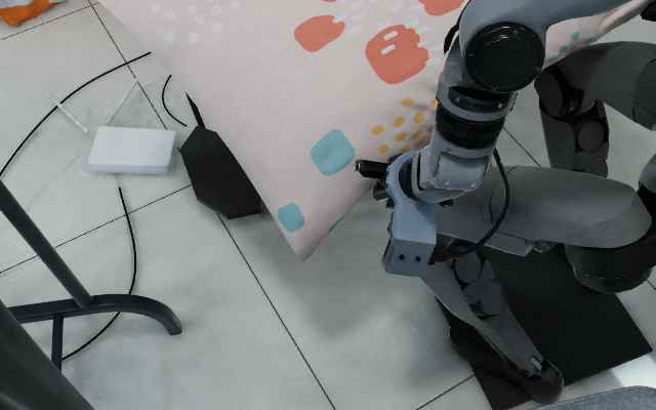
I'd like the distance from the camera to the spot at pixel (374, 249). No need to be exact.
approximately 4 feet

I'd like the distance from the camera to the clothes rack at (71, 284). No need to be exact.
approximately 4 feet

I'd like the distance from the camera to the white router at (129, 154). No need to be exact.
approximately 5 feet

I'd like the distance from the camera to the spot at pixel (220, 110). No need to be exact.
approximately 3 feet

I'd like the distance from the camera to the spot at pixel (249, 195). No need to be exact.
approximately 5 feet

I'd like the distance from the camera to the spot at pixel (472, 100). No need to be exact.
approximately 2 feet

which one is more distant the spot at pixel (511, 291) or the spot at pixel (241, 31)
the spot at pixel (511, 291)

